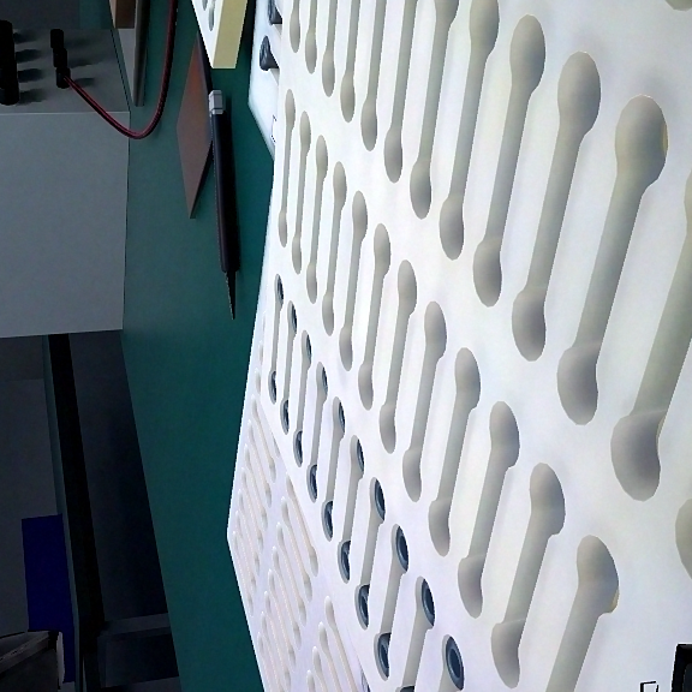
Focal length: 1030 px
Prompt: Tell me the sideways offset of point 663,356 relative to the end effector. Measure in cm. Tell me briefly.
Response: It comes to 3.8 centimetres to the right.

Prompt: How far left or right of the fingertips is point 389,174 (cm)? Tell me briefly.
Response: 1.0 centimetres to the right or so.

Prompt: How far is point 324,544 from my fingertips (cm)? Tell me briefly.
Response: 19.0 centimetres, roughly.

Prompt: Question for the scene: gripper goes 2 centimetres ahead in its facing direction — is point 663,356 still beyond it? Reply YES or NO.
Response: YES

Prompt: How far should the end effector advance along its axis to be level with point 389,174 (cm)? Tell me briefly.
Response: Something like 12.4 centimetres.

